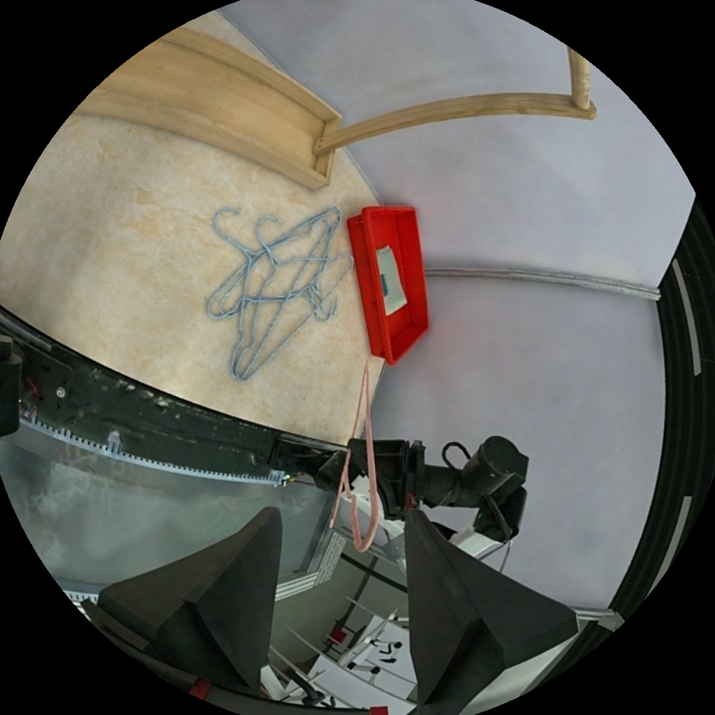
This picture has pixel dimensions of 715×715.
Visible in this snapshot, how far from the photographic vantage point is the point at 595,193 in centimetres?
36.2

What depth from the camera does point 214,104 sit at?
0.26 m

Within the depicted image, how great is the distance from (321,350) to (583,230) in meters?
0.83

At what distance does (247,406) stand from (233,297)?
20.8 centimetres

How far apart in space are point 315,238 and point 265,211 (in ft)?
0.46

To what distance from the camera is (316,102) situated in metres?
0.39

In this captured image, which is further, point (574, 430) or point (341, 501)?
point (341, 501)

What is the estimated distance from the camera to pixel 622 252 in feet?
1.46

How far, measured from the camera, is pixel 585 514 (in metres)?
0.41

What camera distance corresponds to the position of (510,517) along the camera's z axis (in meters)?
0.25

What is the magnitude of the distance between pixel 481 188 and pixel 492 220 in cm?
12.6

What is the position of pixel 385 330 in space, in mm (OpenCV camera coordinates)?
(73, -71, 680)

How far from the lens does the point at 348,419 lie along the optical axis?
73.6 centimetres

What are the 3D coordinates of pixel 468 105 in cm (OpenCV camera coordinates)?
(18.1, -41.3, 25.1)

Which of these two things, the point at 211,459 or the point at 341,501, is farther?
the point at 341,501

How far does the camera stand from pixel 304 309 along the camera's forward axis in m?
0.55

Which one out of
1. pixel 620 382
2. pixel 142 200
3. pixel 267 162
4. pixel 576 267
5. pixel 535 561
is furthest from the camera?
pixel 576 267
